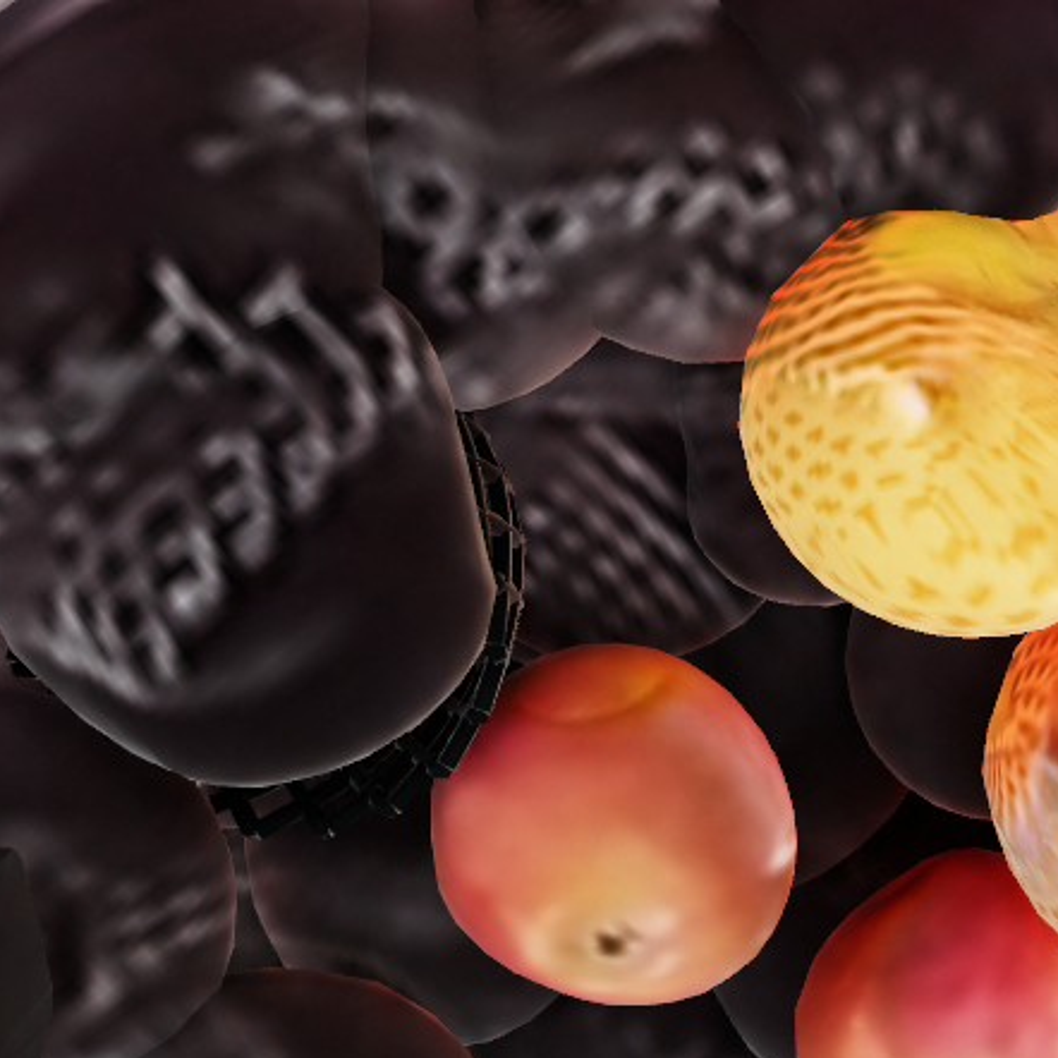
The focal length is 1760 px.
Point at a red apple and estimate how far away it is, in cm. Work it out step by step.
Location: (625, 752)
Edge pixels: (521, 974), (720, 686)
Size in the image = sqrt((720 - 521)^2 + (974 - 686)^2) = 350 px
True size: about 6.8 cm
Depth = focal length * true size / size in the image = 1760 * 6.8 / 350 = 34.2 cm
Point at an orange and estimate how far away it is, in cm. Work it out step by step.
Location: (1008, 501)
Edge pixels: (857, 218), (1046, 626)
Size in the image = sqrt((1046 - 857)^2 + (626 - 218)^2) = 450 px
True size: about 7.6 cm
Depth = focal length * true size / size in the image = 1760 * 7.6 / 450 = 29.7 cm
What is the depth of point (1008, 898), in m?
0.358
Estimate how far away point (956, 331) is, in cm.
28.2
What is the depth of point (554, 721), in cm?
33.8
